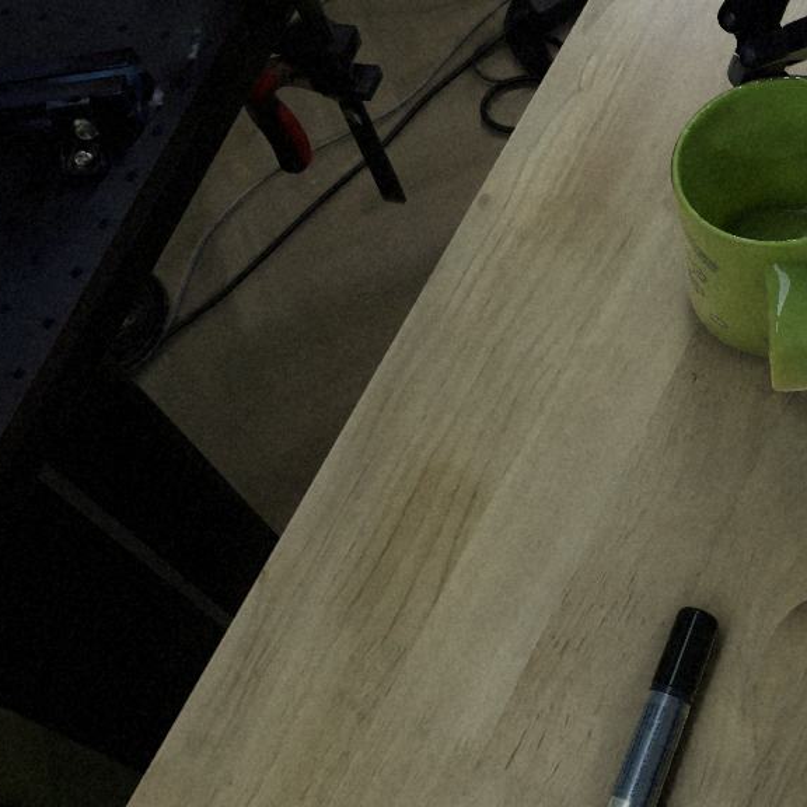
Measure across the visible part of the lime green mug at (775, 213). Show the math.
True span: about 12.4 cm
Endpoints: (759, 355), (792, 74)
Apparent span = sqrt((792 - 759)^2 + (355 - 74)^2) = 283 px
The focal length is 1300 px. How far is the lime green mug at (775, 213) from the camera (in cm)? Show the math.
Distance from the camera = focal length * true span / apparent span = 1300 * 12.4 / 283 = 57.0 cm
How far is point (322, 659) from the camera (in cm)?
60.0
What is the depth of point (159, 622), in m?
1.091
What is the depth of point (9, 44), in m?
0.756
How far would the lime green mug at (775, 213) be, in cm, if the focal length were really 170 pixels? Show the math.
Distance from the camera = focal length * true span / apparent span = 170 * 12.4 / 283 = 7.4 cm
